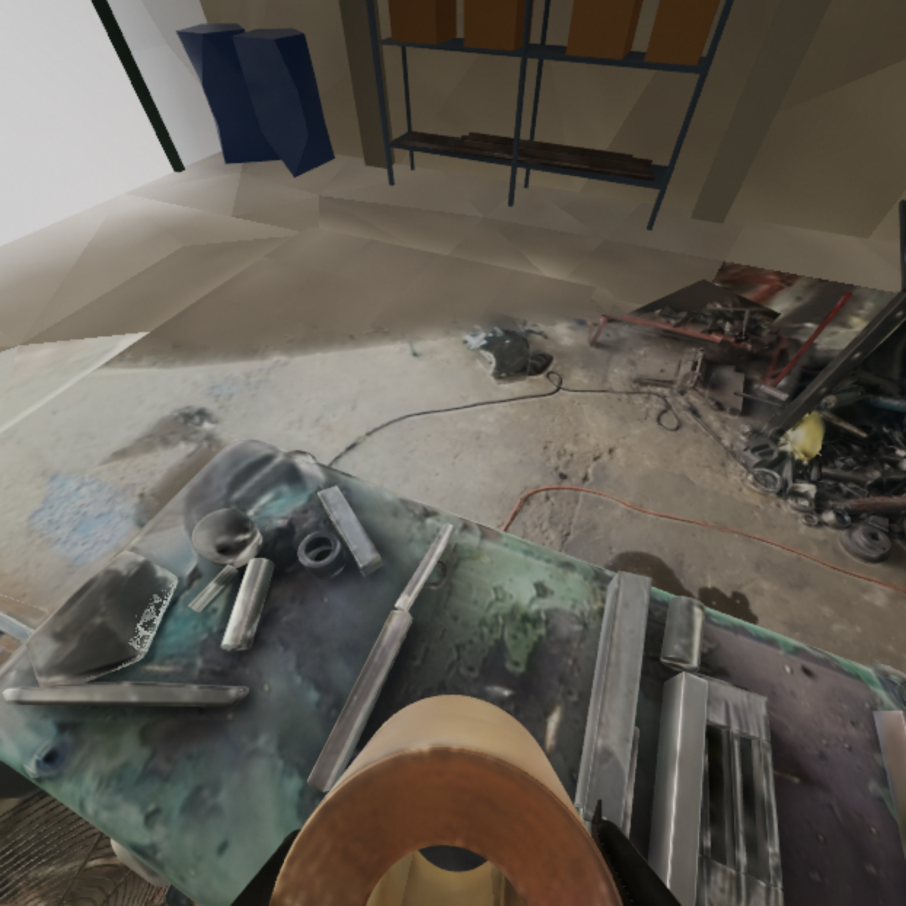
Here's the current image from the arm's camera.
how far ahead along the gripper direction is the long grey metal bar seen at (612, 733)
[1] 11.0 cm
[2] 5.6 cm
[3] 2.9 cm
2

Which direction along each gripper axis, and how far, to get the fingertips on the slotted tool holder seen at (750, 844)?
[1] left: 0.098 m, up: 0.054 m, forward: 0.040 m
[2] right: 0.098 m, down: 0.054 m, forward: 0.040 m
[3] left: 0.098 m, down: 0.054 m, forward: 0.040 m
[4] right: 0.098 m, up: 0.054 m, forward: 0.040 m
2

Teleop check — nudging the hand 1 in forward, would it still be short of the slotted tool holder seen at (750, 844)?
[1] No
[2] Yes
2

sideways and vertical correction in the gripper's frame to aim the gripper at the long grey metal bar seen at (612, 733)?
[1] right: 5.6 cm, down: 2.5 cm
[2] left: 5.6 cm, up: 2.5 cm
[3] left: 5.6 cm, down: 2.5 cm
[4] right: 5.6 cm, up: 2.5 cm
1

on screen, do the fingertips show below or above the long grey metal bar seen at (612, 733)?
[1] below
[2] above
1

